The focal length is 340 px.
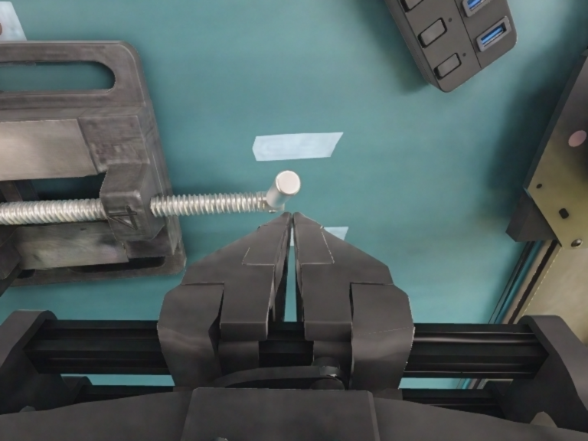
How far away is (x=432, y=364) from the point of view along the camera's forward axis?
0.09 metres

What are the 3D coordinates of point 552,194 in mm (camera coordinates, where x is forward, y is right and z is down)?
(242, 182, -19)

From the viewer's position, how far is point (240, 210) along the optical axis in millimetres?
203

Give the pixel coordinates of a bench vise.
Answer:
(125, 128)

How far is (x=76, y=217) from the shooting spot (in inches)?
7.57

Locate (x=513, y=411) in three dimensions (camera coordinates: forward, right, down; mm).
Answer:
(97, 62, 54)

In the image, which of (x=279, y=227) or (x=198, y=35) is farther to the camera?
(x=198, y=35)

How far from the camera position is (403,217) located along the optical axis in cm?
27.6

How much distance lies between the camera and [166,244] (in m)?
0.23

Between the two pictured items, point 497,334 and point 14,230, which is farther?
point 14,230

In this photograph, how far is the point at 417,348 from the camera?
0.09m

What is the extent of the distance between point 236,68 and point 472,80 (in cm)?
14.8

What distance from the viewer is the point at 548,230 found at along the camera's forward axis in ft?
0.87

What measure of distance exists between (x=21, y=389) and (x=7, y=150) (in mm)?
153

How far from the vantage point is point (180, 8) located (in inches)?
7.12

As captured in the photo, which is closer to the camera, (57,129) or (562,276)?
(57,129)

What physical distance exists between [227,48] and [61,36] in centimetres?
8.6

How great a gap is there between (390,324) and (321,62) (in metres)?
0.17
